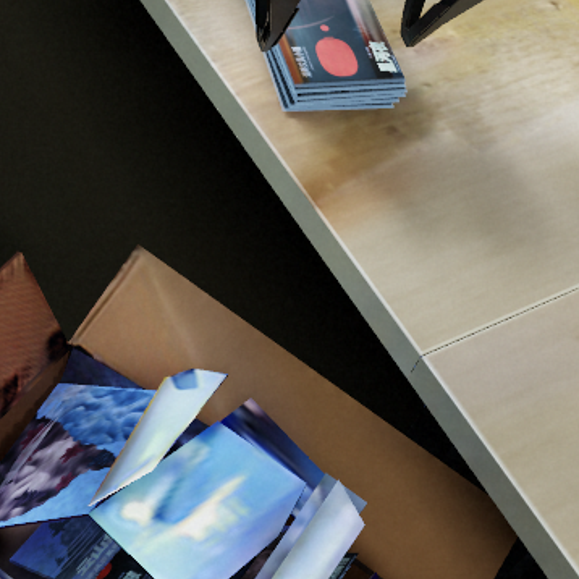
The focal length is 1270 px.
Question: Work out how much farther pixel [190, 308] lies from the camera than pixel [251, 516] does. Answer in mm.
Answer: Taking pixel [251, 516] as the reference, pixel [190, 308] is farther away by 158mm.

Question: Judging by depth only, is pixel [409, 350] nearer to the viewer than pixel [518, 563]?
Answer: Yes.

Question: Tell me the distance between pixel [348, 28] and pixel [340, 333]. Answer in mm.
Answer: Measured point to point, pixel [348, 28] and pixel [340, 333] are 844mm apart.

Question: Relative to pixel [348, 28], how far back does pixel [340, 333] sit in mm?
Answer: Subtracting the depth of pixel [348, 28] from that of pixel [340, 333] gives 814mm.

